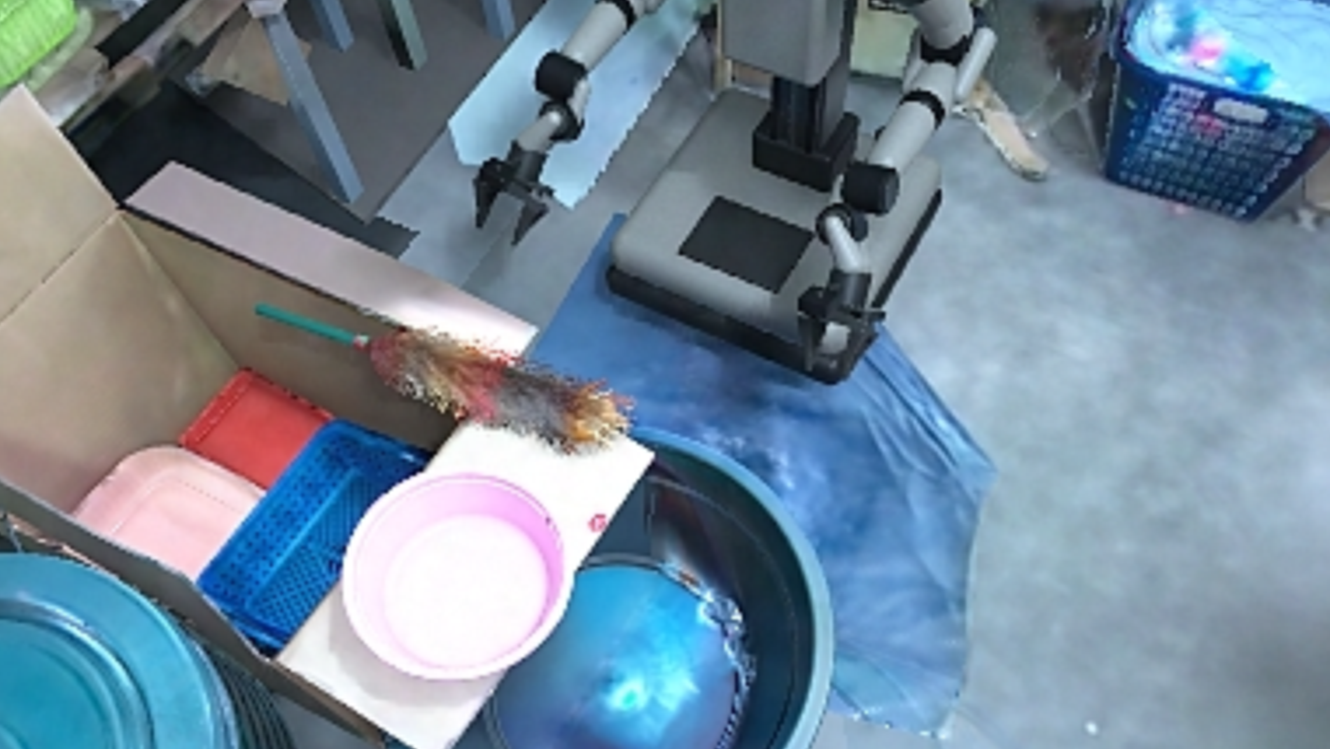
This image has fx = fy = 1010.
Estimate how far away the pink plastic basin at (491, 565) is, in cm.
108.5
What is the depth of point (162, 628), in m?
0.939
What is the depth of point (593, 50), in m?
1.484
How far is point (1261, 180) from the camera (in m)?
1.870
